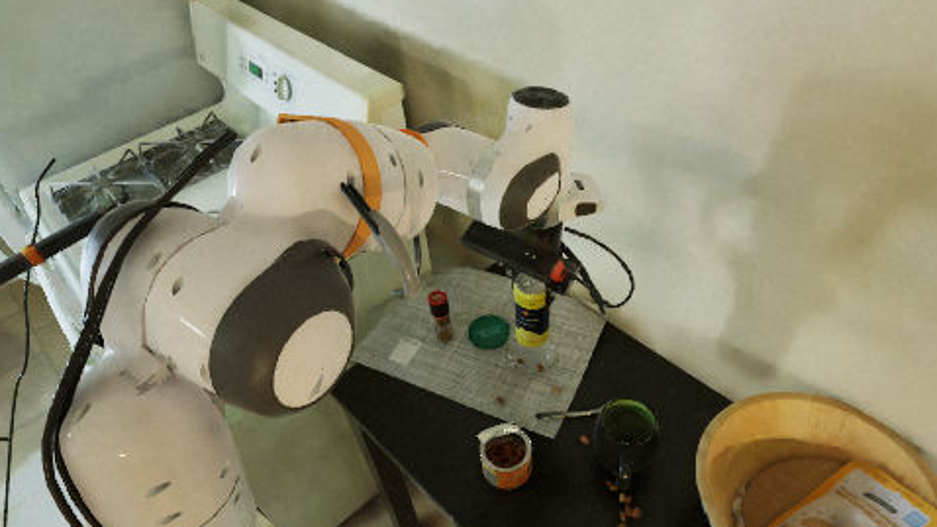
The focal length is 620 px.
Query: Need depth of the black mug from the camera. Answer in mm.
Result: 1064mm
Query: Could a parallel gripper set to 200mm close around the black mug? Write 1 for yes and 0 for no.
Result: 1
